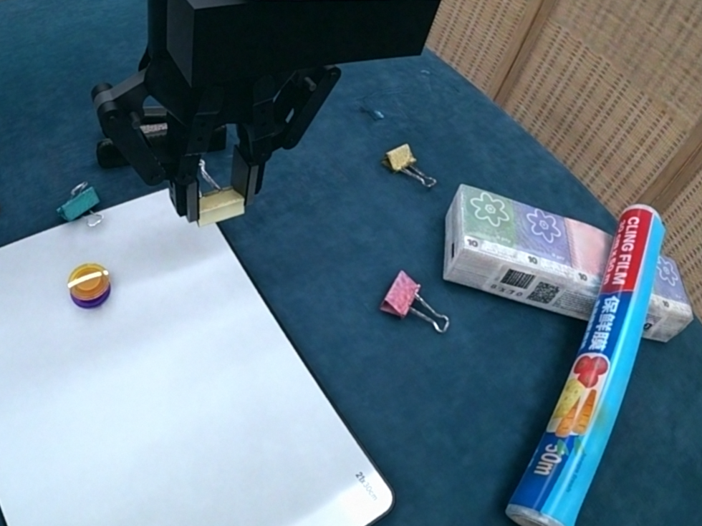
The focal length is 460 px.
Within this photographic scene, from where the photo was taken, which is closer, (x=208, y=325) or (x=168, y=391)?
(x=168, y=391)

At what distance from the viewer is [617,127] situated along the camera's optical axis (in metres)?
0.878

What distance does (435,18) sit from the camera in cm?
114.8

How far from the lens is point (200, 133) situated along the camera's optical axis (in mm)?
208

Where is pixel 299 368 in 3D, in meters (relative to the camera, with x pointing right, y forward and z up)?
(-0.034, 0.295, -0.070)

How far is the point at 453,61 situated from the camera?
1.179 m

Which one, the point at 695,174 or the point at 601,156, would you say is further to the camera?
the point at 601,156

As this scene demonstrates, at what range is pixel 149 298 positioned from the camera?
11.60 inches

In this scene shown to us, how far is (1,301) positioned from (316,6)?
29.6cm

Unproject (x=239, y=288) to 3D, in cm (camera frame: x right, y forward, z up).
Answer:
(-7.9, 31.8, -1.9)

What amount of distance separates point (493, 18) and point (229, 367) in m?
1.105

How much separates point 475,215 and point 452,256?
40 mm

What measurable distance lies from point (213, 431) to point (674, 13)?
102.9cm

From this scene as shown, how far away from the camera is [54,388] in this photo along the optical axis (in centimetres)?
23.9

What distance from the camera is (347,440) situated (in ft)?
0.901

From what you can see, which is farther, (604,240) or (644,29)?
(644,29)

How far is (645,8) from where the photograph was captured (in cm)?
70.4
